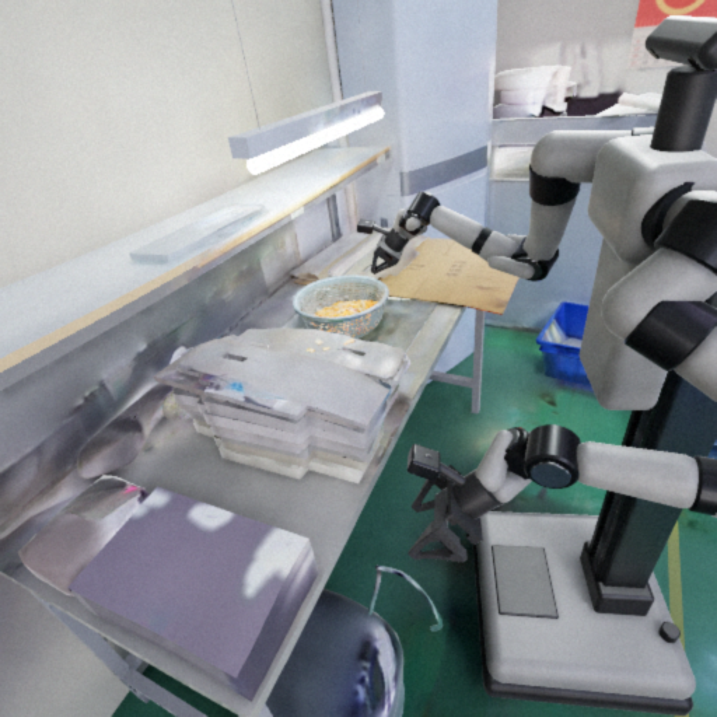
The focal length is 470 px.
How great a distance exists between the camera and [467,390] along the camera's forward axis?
2.249m

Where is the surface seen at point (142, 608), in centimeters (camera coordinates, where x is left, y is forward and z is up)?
(31.4, 68.2, -36.3)

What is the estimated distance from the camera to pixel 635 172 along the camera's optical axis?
59.9 centimetres

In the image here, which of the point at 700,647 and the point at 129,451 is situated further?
the point at 700,647

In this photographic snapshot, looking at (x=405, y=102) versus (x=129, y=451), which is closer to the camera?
(x=129, y=451)

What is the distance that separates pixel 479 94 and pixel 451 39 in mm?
254

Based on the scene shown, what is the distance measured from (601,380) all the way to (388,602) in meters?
1.053

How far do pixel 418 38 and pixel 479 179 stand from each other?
2.086 ft

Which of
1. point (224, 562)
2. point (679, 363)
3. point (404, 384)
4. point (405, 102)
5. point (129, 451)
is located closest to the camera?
point (679, 363)

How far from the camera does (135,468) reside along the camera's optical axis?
1.005 m

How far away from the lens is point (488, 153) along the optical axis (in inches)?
76.61

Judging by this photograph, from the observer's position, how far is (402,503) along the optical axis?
5.826 feet

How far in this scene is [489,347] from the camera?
8.194 ft

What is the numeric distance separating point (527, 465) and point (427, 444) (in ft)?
4.698

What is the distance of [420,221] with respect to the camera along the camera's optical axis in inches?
44.36

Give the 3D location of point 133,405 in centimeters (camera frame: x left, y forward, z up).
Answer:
(52.6, 110.1, -11.0)

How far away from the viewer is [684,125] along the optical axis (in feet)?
1.942
